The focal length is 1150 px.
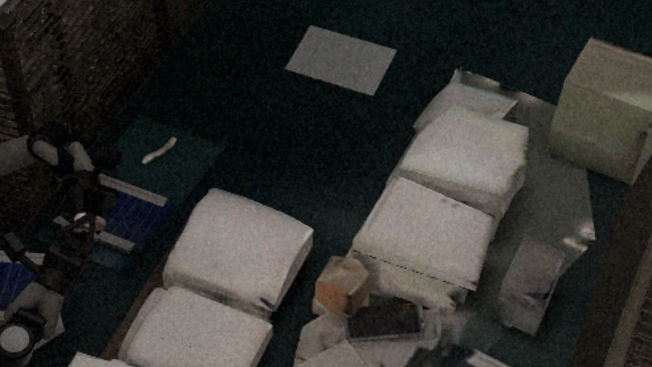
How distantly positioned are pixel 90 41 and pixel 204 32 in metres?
0.375

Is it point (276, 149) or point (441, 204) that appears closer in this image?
point (441, 204)

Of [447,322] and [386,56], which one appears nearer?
[447,322]

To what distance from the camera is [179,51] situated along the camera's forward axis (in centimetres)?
294.5

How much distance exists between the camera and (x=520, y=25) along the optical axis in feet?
9.991

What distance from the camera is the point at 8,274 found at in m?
2.307

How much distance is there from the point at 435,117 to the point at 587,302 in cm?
58.1

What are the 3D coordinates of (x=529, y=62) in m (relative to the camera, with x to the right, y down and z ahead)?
(0.527, -0.313, 2.948)

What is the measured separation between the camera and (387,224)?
2.387 metres

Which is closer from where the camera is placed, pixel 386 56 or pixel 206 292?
pixel 206 292

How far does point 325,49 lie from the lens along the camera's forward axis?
295.5 centimetres

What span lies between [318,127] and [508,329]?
704 millimetres

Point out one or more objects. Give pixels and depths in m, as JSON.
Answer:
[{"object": "wire rack", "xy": [51, 35], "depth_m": 2.489}]

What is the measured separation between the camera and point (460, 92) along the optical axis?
2753mm

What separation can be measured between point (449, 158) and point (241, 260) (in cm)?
50.2

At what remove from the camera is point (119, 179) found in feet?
8.700

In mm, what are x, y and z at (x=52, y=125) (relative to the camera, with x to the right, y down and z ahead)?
(-513, -112, 2248)

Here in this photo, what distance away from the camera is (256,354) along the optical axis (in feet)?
7.452
